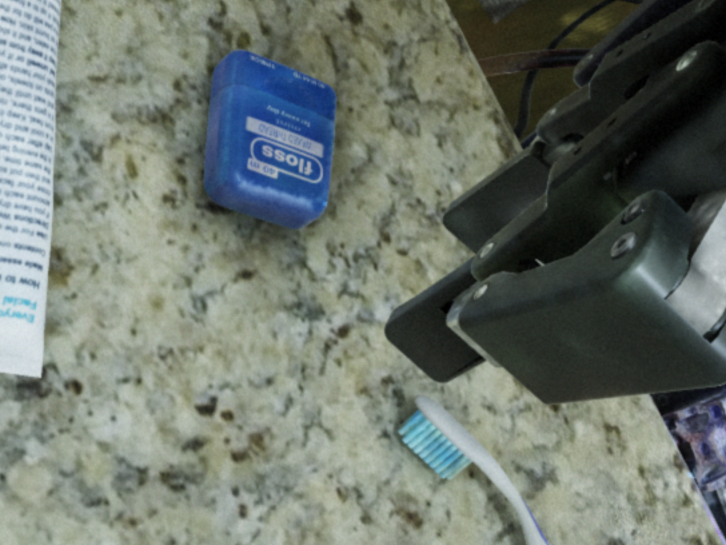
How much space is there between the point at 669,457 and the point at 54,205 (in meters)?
0.256

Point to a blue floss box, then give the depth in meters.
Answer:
(252, 158), 0.354 meters

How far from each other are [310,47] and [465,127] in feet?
0.232

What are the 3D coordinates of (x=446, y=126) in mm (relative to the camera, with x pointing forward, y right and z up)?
(434, 31, 55)

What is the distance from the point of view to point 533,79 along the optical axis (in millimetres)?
731

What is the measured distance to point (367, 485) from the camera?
0.362 meters

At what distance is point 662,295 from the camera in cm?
18.3

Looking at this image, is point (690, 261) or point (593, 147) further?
point (593, 147)

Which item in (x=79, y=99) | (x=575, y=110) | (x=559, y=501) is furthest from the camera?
(x=559, y=501)

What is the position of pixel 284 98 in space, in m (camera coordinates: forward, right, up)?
(0.369, -0.025, 0.056)

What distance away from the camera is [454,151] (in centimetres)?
43.2

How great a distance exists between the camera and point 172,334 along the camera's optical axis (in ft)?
1.113

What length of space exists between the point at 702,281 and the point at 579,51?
0.570 meters

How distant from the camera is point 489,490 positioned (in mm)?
390

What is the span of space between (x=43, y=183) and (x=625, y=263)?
0.187 metres

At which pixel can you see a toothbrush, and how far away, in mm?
(455, 444), 365 mm

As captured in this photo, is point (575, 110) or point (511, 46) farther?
point (511, 46)

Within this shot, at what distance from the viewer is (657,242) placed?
0.184 m

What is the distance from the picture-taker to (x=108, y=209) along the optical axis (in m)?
0.340
